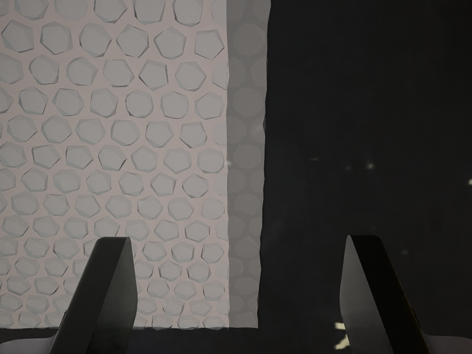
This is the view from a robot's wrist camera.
Input: Tell me the along-axis distance from the gripper's tips to the spot at (x=398, y=217). I need it in cm. Number only.
Output: 6.5
Input: The spot at (x=438, y=319) closer than 34 cm to the fingertips? Return a boolean.
Output: true
Input: For alignment with the spot at (x=397, y=207), is a left correction of the hand required? Return a boolean.
Output: false
Input: Sighting down the gripper, is the spot at (x=398, y=217) within 5 cm of that line? Return a boolean.
Output: false
Input: tcp to the spot at (x=397, y=207) along the approach axis, how far
I need it in cm. Number only.
Output: 6.5
